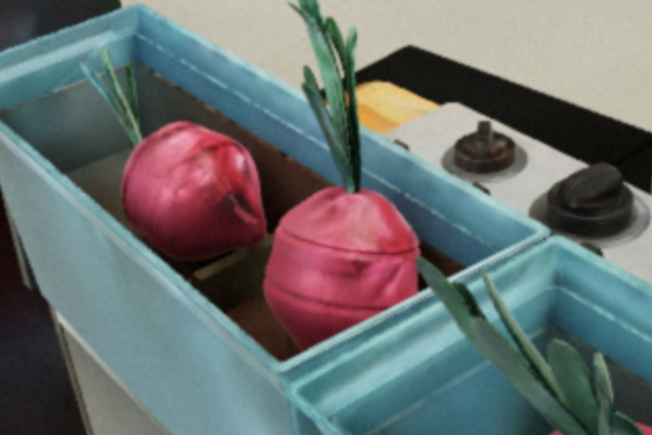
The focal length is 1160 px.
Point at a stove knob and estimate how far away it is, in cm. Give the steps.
Position in the image: (593, 193)
Opposite edges: (545, 218), (631, 189)
Size in pixels = sqrt((631 - 545)^2 + (218 - 189)^2) = 91 px
True size: about 4.6 cm
Depth = focal length * true size / size in pixels = 1160 * 4.6 / 91 = 58.6 cm
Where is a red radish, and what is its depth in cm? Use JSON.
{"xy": [208, 206], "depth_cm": 42.3}
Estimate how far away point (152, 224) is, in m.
0.433
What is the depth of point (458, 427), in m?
0.342
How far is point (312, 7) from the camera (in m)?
0.359
